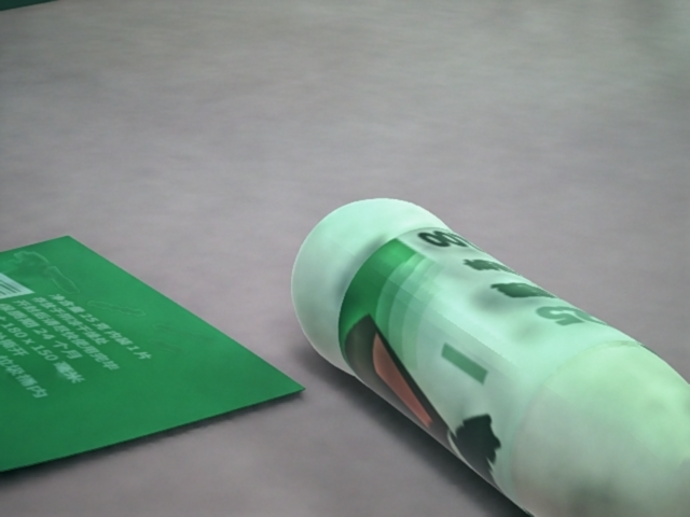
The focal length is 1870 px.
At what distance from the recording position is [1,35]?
0.618m

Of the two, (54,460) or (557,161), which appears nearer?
(54,460)

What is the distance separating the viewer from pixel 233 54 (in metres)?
0.612

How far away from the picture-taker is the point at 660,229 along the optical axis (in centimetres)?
48.2

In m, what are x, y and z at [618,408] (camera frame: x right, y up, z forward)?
(0.046, -0.025, 0.313)

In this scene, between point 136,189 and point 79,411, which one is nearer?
point 79,411

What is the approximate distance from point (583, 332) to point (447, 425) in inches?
1.24

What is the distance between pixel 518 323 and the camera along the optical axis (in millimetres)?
337

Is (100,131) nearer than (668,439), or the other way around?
(668,439)

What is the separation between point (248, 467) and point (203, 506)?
0.056ft

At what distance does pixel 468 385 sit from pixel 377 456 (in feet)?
0.102

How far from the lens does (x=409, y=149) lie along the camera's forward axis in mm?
531

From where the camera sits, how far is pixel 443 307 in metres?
0.348

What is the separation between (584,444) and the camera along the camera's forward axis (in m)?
0.313

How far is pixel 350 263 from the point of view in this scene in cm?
37.3

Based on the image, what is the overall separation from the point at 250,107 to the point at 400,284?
0.689 ft

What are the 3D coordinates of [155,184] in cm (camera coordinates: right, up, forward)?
(-5.0, 1.9, 49.2)
